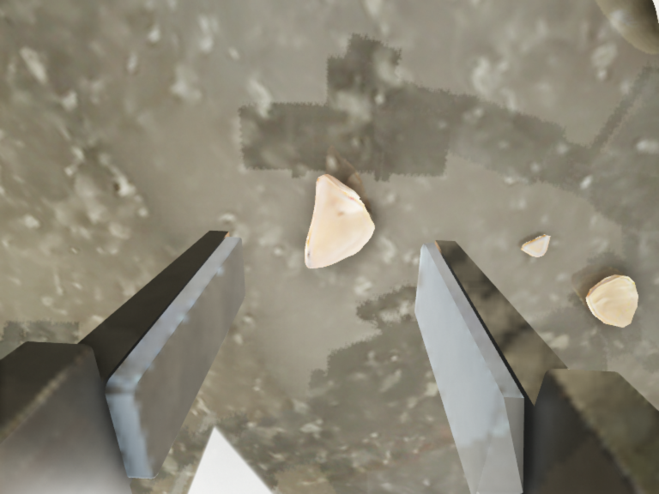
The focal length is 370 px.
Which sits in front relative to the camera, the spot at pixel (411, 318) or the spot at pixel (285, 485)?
spot at pixel (411, 318)
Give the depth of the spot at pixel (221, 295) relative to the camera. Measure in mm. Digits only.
64
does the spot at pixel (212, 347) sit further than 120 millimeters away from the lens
no
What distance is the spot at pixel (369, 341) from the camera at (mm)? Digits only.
158
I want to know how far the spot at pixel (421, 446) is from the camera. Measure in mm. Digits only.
181
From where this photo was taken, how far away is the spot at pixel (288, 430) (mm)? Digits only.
181
